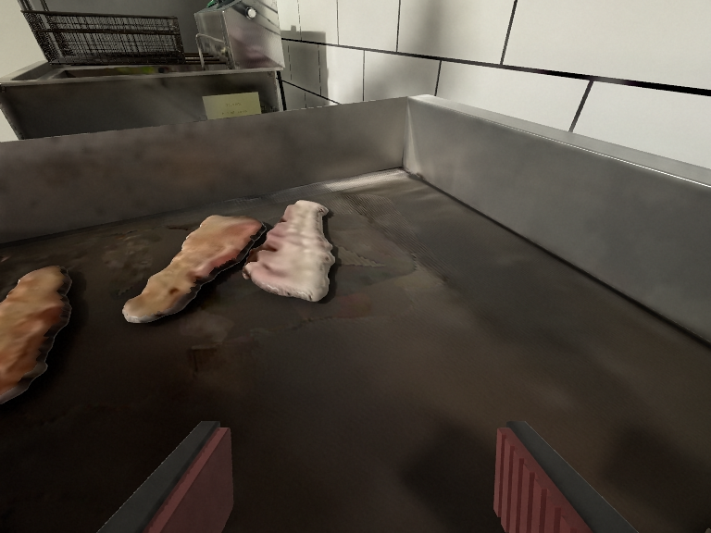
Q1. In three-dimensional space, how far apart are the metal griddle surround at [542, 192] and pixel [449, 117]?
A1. Roughly 0.120 metres in a straight line.

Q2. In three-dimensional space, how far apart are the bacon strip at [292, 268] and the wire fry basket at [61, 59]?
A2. Roughly 0.683 metres in a straight line.

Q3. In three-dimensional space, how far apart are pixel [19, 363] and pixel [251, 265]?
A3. Roughly 0.123 metres in a straight line.

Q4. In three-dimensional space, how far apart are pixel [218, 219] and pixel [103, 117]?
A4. Roughly 0.458 metres in a straight line.

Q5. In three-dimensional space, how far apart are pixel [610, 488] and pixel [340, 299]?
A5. Roughly 0.152 metres in a straight line.

